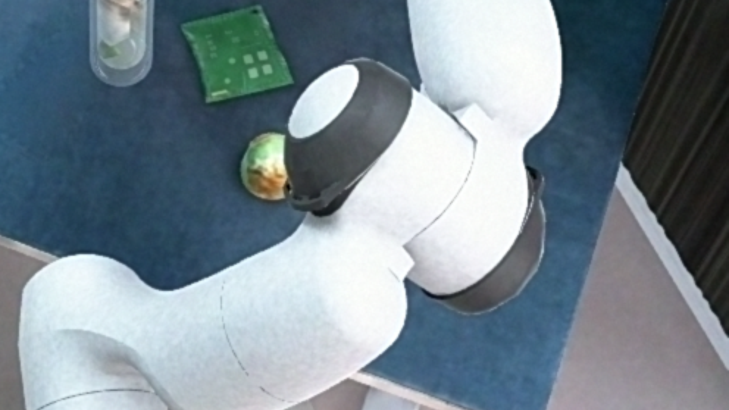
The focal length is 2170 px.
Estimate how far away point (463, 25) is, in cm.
159.3
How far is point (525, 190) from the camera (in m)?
1.583
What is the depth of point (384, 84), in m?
1.530
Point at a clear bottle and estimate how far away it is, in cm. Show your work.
Pixel: (109, 16)
Edges: (90, 13), (152, 13)
Size in pixels = 152 - 90 = 62 px
Real size: about 6.1 cm
Distance from the camera = focal length * real size / size in pixels = 2170 * 6.1 / 62 = 213.5 cm
